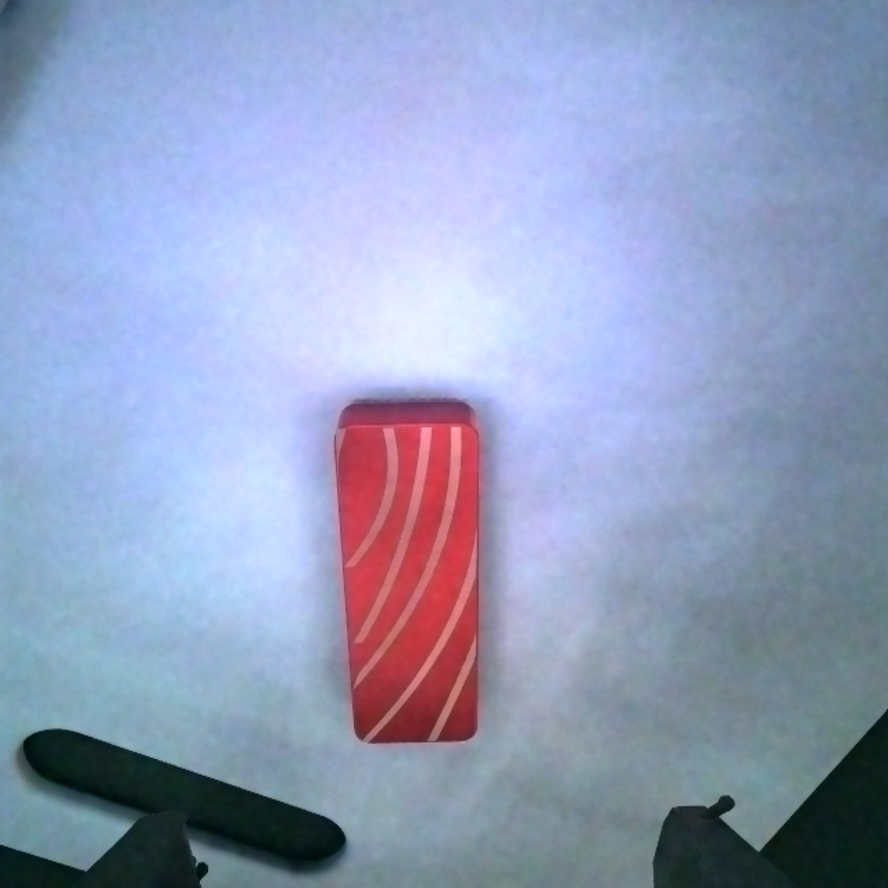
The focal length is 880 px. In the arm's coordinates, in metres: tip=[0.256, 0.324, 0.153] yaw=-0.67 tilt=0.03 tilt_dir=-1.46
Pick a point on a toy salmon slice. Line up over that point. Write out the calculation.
Toy salmon slice: at (408, 459)
Spot straight below the gripper: (429, 559)
Error right in the image ≈ -0.003 m
Error up in the image ≈ 0.022 m
Image right, in the arm's axes = (cos(yaw), sin(yaw)) = (cos(-0.67), sin(-0.67)) = (0.784, -0.621)
Image up, in the arm's axes = (-sin(yaw), cos(yaw)) = (0.621, 0.784)
Move = error right × image right + error up × image up = -0.003 × (0.784, -0.621) + 0.022 × (0.621, 0.784) = (0.011, 0.019) m
Goal = tip + move = (0.256, 0.324) + (0.011, 0.019) = (0.267, 0.343) m
Length of the move = √(0.011² + 0.019²) = 0.022 m
Lined up to begin with (within 0.02 m)? 0.022 ≥ 0.02, so no
